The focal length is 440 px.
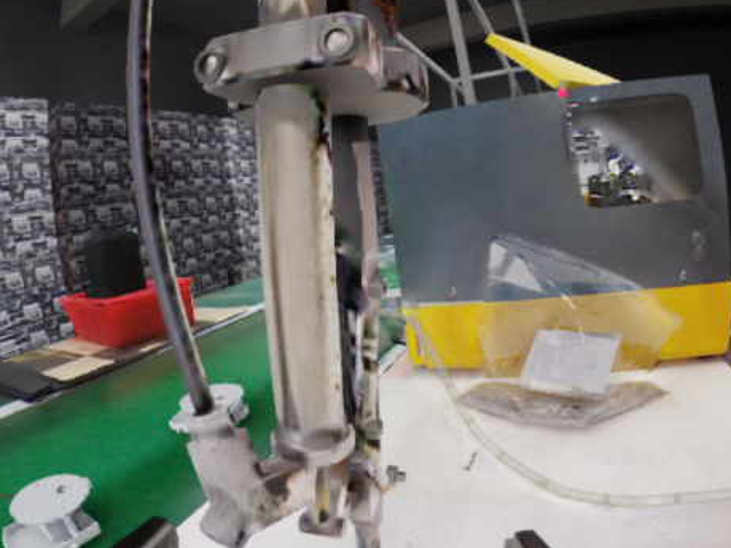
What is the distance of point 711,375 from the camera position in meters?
0.301

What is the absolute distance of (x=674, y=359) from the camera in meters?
0.343

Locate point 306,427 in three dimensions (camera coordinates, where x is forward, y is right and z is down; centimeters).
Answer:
(7.6, -1.1, 2.8)

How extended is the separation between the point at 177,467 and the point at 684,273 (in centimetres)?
47.7

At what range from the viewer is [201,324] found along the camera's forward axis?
840mm

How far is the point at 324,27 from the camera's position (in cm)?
5.9

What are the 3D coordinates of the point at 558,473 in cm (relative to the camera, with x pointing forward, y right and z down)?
(24.8, 12.3, 13.2)

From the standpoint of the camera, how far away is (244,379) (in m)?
0.528

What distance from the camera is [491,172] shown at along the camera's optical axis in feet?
1.275

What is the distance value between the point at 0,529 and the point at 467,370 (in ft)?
1.488

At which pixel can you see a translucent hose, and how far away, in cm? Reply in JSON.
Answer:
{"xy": [453, 395], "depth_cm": 33.4}

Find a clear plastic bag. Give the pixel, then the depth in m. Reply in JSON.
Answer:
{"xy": [567, 362], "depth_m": 0.308}

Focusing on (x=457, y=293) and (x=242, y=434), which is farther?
(x=457, y=293)

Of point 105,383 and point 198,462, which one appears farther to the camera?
point 105,383

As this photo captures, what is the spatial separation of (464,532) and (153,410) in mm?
383

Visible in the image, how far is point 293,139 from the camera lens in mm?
67

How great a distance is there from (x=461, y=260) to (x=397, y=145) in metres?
0.129

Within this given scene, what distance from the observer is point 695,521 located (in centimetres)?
16.1

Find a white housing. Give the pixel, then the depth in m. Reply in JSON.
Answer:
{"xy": [58, 496], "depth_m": 0.227}

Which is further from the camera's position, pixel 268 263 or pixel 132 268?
pixel 132 268
